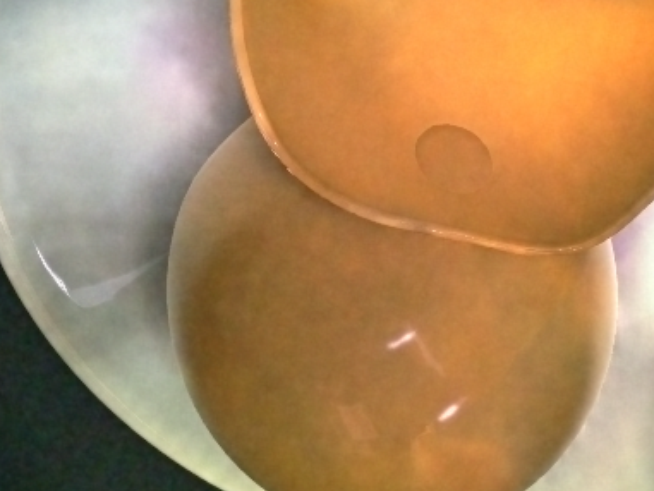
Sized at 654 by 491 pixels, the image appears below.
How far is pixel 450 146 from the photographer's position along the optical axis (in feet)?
0.423

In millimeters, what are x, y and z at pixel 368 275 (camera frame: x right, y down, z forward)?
(3, 2, 123)

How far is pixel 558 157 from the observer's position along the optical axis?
129mm

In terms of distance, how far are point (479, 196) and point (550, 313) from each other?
0.43 inches

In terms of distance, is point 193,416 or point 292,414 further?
point 193,416

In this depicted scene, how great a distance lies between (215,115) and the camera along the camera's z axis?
14.9 cm

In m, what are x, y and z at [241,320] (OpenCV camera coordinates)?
(-0.007, 0.006, 0.127)

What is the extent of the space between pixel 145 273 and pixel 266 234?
0.029m

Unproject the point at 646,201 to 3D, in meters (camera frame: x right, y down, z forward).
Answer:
(0.025, -0.003, 0.122)

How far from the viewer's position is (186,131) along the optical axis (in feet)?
0.489

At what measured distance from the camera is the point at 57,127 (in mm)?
144

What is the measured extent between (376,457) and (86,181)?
4.2 cm

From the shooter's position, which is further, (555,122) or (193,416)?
(193,416)

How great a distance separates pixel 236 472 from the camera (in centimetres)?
16.0

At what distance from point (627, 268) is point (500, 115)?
30 millimetres

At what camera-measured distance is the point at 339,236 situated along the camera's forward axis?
12.4 centimetres

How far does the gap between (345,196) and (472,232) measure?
0.037ft

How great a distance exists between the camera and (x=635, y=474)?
0.528 ft

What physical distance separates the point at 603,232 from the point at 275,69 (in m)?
0.028

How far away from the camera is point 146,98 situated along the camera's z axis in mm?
146
